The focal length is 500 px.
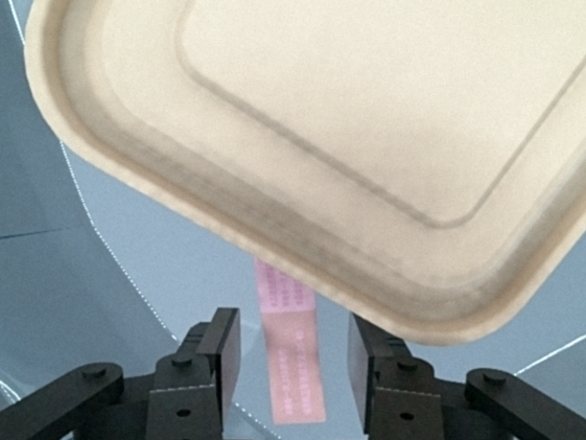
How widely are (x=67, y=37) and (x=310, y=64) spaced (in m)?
0.05

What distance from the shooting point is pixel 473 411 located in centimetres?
10.4

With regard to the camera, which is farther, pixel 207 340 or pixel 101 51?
pixel 207 340

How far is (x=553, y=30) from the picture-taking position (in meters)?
0.10

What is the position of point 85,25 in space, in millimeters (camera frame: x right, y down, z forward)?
(-43, -40, 108)

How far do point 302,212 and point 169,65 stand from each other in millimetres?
39

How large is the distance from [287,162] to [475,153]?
1.50 inches

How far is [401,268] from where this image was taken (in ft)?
0.37

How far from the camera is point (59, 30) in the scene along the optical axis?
0.11m

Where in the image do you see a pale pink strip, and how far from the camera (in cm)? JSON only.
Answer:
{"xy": [281, 290], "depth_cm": 15.5}

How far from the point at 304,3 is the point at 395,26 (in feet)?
0.06

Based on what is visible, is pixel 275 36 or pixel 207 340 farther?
pixel 207 340

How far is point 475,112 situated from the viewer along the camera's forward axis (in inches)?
3.94

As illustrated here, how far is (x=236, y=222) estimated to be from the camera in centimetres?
11.7

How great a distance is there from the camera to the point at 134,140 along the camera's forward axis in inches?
4.49

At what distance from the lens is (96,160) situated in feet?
0.36

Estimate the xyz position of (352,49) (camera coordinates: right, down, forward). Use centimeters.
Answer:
(1.1, -3.2, 9.7)
